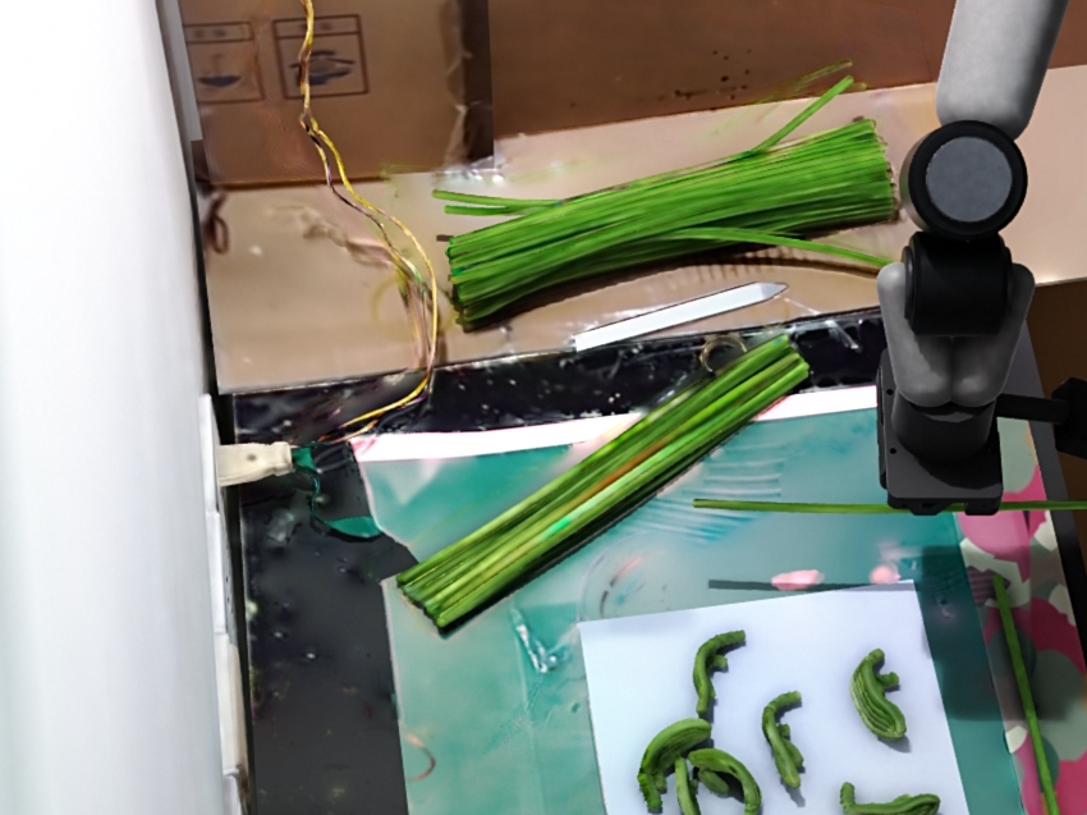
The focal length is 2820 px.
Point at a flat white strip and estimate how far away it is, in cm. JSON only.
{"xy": [734, 297], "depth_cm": 185.9}
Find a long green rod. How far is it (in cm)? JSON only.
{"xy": [757, 506], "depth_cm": 170.3}
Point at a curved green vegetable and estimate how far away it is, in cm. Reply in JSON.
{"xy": [778, 745], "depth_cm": 166.7}
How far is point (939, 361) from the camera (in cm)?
155.8
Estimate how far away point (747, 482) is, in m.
1.790
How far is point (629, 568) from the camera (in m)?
1.756
